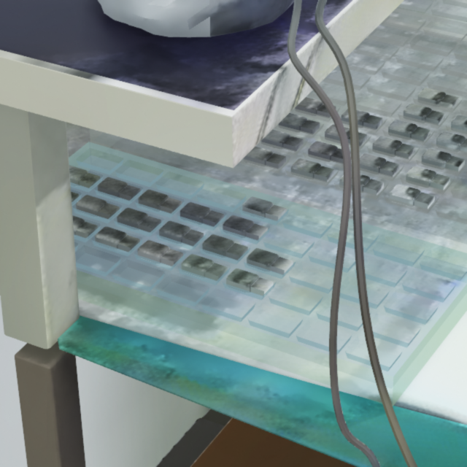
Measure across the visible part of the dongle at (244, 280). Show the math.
Physical span ≈ 2.9 cm
Opposite edges: (228, 275), (269, 288)
Apparent span = √((269 - 228)² + (288 - 275)²) = 43 px
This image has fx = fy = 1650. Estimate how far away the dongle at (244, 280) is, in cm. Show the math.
Depth = focal length · physical span / apparent span = 1650 · 2.9 / 43 = 111.3 cm
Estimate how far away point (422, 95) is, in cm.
125.2
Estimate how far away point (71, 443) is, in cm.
113.7
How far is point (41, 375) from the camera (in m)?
1.091
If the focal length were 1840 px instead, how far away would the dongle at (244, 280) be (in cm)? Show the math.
Depth = focal length · physical span / apparent span = 1840 · 2.9 / 43 = 124.1 cm
